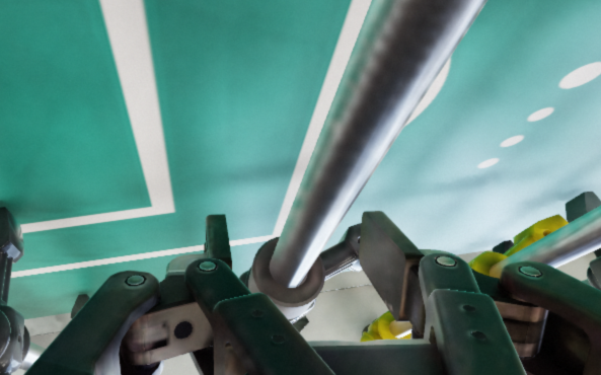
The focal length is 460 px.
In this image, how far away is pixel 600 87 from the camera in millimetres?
294

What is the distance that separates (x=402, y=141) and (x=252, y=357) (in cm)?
22.7

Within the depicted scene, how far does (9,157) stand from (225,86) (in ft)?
0.37

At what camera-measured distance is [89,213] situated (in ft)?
0.91

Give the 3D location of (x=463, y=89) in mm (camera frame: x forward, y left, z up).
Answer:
(258, -78, 51)

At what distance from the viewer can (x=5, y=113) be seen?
176 mm

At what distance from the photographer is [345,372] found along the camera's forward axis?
93 millimetres

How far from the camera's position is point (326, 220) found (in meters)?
0.14

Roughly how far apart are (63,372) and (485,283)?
0.11 metres

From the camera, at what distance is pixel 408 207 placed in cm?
40.5

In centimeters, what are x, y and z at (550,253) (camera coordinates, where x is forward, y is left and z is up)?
(27.3, -12.2, -3.3)

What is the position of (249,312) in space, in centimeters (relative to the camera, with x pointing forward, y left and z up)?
(9.6, 1.2, -2.5)

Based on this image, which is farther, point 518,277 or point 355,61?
point 518,277

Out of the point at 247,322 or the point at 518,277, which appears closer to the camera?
the point at 247,322

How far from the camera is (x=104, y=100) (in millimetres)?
187

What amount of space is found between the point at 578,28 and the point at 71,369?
0.812 feet

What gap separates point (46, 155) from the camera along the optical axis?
210mm

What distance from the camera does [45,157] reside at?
0.21m

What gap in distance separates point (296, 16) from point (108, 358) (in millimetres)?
137

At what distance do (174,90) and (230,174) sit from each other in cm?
9.1
